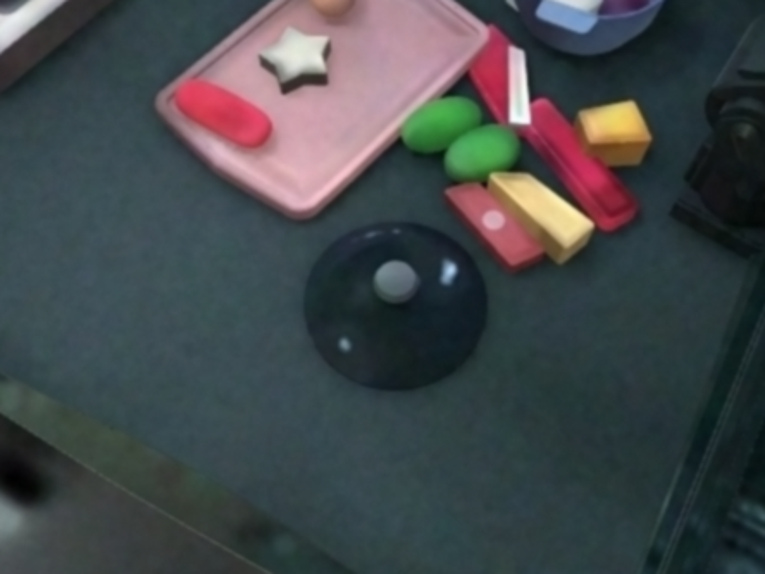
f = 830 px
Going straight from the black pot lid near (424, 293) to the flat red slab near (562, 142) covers 15.9 centimetres.
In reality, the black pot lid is 11.9 centimetres wide.
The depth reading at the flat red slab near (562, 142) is 58.8 centimetres.
